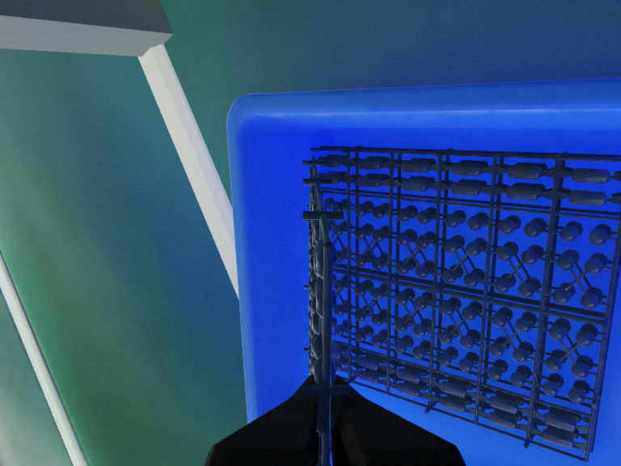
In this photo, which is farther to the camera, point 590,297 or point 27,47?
point 27,47

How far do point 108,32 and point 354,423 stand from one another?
37.4cm

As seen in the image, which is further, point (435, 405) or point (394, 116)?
point (435, 405)

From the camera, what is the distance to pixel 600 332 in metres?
0.263

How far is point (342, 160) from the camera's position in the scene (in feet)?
1.047

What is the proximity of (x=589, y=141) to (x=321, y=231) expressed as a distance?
0.183 meters

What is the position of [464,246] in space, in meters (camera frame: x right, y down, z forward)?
(0.097, 0.008, 0.302)

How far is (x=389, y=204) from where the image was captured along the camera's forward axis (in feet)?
1.006

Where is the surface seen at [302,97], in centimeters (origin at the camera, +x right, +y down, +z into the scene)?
(-0.4, -7.2, 25.4)

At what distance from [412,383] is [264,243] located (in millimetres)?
144

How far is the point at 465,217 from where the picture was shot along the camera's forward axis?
0.289m

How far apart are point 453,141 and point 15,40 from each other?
0.310 m

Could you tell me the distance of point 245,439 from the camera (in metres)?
0.097

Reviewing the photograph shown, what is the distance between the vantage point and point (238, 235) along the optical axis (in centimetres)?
30.5

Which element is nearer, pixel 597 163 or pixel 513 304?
pixel 597 163

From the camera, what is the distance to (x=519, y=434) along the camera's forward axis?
0.310 meters

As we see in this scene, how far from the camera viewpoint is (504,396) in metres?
0.301

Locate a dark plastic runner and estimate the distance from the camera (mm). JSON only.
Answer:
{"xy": [318, 352], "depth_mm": 143}
